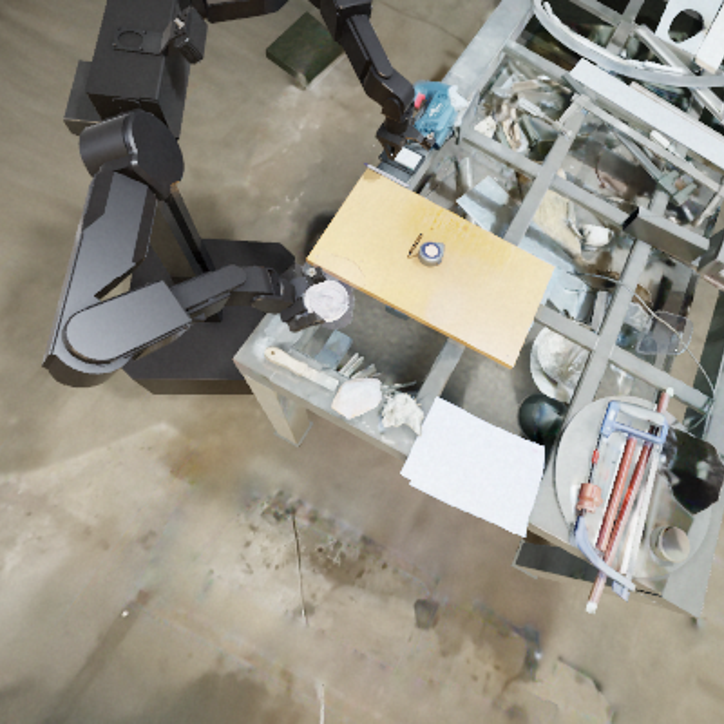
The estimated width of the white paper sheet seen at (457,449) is 8.2 inches.
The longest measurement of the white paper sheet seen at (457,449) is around 12.3 inches.
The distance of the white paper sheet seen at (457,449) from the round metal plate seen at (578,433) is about 12.5 inches.
